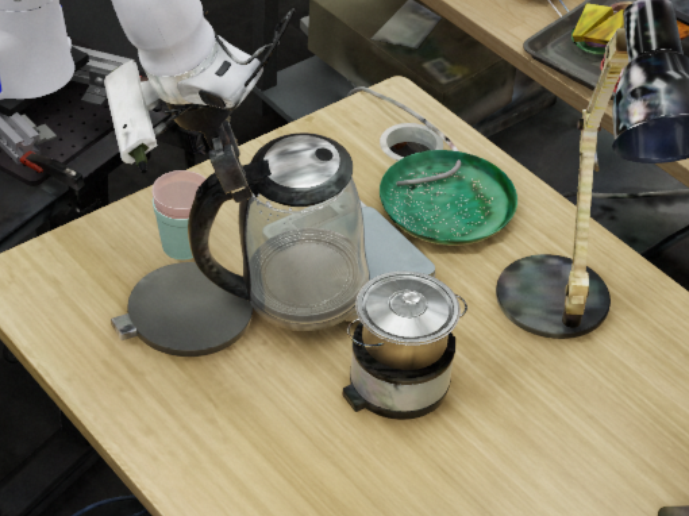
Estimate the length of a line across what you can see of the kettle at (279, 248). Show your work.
True span ≈ 24.0 cm
Edges: (260, 148), (296, 330)
Span in pixels = √((296 - 260)² + (330 - 148)²) = 186 px
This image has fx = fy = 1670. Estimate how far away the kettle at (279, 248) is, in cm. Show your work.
Distance = focal length × true span / span in pixels = 1670 × 24.0 / 186 = 215.5 cm
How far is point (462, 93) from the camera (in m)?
3.382
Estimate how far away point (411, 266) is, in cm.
216.7
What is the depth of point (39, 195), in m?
2.333
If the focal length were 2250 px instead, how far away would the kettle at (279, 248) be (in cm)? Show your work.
Distance = focal length × true span / span in pixels = 2250 × 24.0 / 186 = 290.3 cm
